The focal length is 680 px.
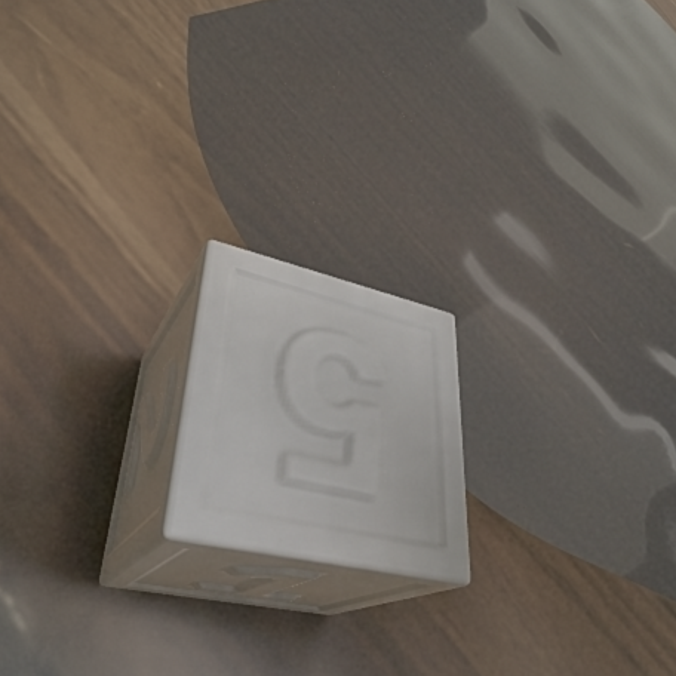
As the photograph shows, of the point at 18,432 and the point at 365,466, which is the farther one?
the point at 18,432

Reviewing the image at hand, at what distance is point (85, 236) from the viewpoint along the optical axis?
0.162 metres

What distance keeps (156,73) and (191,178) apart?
0.037m

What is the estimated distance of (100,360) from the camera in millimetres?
151

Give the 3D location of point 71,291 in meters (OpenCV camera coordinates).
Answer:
(-0.062, -0.011, 0.155)

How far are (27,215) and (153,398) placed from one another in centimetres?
6.3

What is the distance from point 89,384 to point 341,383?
6.4cm

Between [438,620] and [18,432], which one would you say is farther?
[438,620]

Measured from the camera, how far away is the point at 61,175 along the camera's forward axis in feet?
0.546

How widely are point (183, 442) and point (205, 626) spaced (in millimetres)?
59

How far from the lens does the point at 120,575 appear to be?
11.9 centimetres

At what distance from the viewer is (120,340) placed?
0.155m

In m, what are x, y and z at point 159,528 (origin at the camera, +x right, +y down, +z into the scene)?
(-0.025, 0.026, 0.093)

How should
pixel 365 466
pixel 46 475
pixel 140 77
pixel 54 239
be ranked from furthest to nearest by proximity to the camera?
pixel 140 77, pixel 54 239, pixel 46 475, pixel 365 466

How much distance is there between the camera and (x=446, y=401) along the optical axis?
0.124m

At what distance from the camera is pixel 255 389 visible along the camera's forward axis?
0.108 metres

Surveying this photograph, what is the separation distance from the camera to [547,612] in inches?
7.01

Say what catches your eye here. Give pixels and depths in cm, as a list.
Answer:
- white block [300,501]: 10.3 cm
